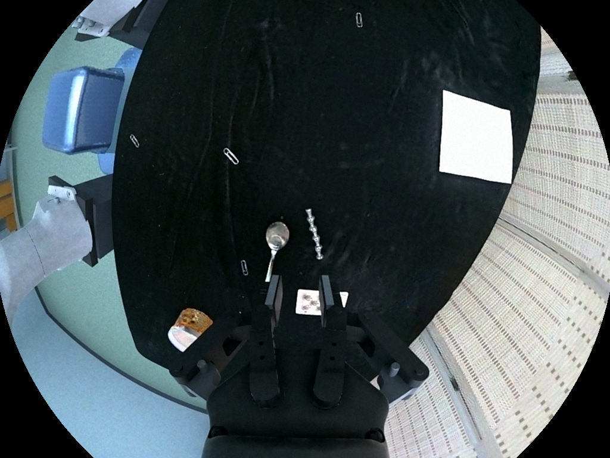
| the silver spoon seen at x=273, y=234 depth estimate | 30.8 centimetres. |
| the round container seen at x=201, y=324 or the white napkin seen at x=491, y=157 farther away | The round container. |
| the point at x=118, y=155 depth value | 25.7 centimetres. |
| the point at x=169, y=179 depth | 27.8 centimetres. |
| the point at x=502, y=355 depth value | 30.7 centimetres. |
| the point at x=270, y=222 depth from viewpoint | 30.5 centimetres. |
